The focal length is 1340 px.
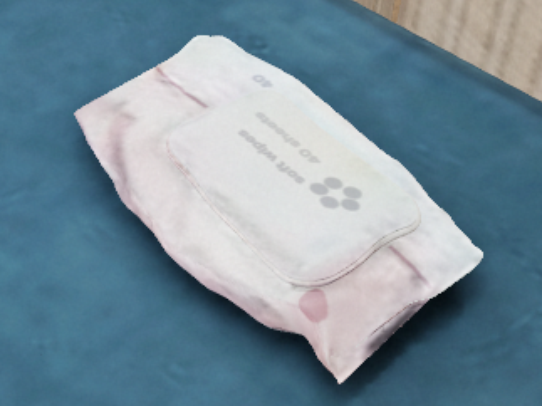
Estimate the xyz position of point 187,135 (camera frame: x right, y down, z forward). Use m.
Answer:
(-0.034, -0.028, 0.550)

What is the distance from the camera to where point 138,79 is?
59.0 cm

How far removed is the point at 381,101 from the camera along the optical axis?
61.9cm

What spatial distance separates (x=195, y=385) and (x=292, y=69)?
0.601 feet

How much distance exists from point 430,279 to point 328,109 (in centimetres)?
10.0

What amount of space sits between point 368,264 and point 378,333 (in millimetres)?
27

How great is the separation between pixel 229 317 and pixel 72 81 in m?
0.15

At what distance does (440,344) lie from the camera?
20.82 inches

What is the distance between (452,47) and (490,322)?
0.77m

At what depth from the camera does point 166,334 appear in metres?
0.52

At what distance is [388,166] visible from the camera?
554 mm

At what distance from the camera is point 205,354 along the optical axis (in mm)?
518

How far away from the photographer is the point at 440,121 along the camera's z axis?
61.2 centimetres

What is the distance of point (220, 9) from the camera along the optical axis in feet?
2.15

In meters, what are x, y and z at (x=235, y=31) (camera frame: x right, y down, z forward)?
(-0.017, -0.083, 0.645)

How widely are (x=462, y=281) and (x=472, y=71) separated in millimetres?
130

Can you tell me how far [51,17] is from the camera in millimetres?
644

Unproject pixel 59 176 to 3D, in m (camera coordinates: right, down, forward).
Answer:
(-0.091, -0.011, 0.574)
